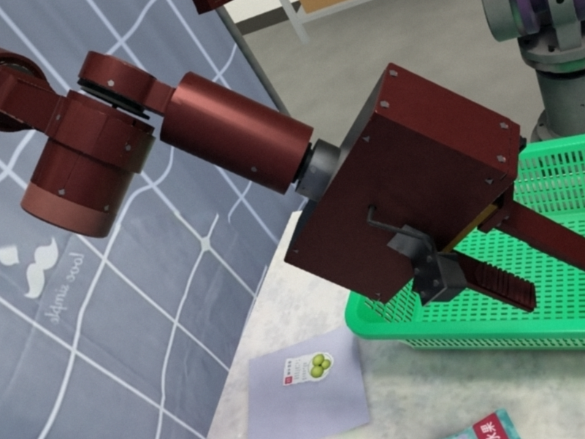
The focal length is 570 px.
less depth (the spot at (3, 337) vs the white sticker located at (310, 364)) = the spot at (3, 337)
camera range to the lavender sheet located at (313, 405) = 0.693 m
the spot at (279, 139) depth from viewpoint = 0.339 m
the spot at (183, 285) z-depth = 0.931 m
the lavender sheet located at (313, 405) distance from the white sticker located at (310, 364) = 0.058 m
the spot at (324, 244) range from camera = 0.385 m
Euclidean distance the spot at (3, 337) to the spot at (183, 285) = 0.352 m
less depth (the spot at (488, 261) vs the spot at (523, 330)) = the spot at (523, 330)
